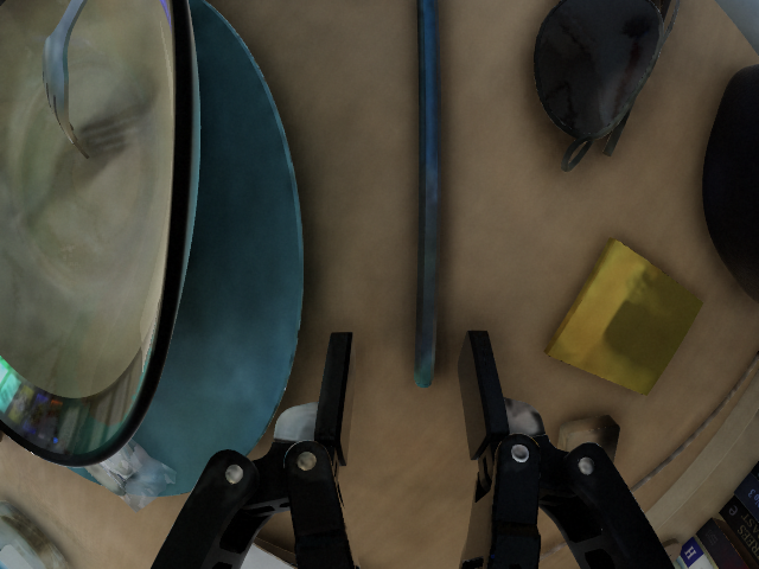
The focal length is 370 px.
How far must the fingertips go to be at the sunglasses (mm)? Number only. 128
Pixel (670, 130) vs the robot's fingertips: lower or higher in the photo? higher
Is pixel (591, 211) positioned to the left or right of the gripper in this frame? right
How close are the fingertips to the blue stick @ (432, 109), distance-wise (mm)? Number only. 80
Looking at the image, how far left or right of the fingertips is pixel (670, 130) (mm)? 117 to the right
